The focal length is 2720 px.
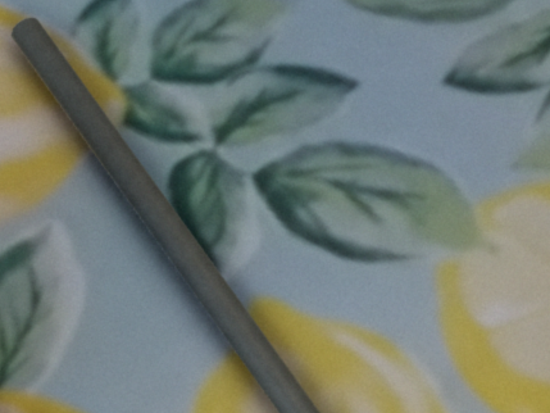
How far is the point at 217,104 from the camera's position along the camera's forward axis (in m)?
0.676

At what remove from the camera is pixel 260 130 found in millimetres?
673

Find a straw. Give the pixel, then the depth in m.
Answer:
(66,87), 0.668 m

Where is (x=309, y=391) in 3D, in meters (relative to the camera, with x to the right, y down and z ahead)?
(0.008, 0.044, 0.638)

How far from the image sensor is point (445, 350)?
0.645m

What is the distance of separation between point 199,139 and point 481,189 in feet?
0.232

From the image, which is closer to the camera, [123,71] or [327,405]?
[327,405]

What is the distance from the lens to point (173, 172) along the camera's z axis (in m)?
0.666

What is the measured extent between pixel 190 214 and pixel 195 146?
1.9 centimetres

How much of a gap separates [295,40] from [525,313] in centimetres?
9.4

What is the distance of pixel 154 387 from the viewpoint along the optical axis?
638 millimetres

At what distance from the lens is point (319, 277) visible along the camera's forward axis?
2.142 feet

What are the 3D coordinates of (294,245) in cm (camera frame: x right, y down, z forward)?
(0.5, 0.9, 65.7)

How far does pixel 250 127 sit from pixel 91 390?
81 millimetres

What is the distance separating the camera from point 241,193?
66.4cm

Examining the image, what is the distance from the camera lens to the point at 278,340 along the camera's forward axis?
2.114 feet
